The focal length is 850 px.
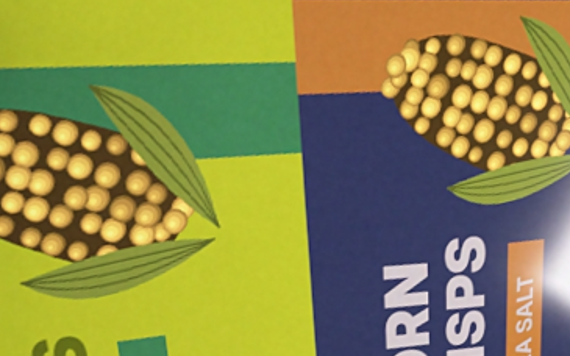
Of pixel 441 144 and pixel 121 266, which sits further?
pixel 441 144

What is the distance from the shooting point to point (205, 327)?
28.5 cm

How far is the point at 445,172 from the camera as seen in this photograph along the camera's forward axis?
0.309 m

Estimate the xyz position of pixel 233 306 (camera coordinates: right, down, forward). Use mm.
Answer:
(-17, 44, 288)

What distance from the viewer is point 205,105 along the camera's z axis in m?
0.266

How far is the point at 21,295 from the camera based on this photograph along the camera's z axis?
0.256 m

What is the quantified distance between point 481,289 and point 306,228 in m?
0.081

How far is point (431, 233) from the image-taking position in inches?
12.34

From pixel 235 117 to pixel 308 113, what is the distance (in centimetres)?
2.6

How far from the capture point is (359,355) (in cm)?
31.4

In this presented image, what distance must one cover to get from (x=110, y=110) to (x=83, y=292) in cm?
5.9

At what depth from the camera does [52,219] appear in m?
0.254

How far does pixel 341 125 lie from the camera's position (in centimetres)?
28.7

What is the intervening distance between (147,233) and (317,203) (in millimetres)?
60

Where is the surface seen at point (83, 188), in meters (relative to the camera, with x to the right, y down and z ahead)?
(-0.061, 0.003, 0.256)

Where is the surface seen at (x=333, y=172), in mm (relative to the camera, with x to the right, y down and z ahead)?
(16, -2, 290)

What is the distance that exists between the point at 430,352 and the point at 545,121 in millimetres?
96

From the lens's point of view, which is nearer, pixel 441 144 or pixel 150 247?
pixel 150 247

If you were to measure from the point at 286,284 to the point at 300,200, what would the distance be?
0.030 meters

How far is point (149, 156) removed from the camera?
10.32 inches
